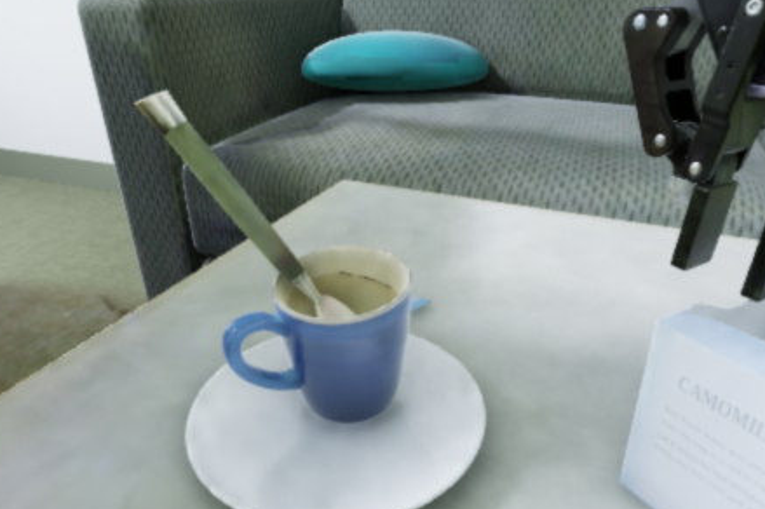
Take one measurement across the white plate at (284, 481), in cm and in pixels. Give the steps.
Physical size ≈ 13.4 cm
Opposite edges: (190, 462), (484, 414)
Size in the image = √((484 - 190)² + (462 - 414)²) = 298 px
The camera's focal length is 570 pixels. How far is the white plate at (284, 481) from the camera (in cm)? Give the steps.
Depth = focal length × physical size / size in the image = 570 × 13.4 / 298 = 25.6 cm
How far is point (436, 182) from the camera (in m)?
0.677
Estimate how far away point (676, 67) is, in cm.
24.4
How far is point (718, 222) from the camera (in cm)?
24.4
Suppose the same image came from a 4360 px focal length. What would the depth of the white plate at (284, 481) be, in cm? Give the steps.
Depth = focal length × physical size / size in the image = 4360 × 13.4 / 298 = 196.1 cm
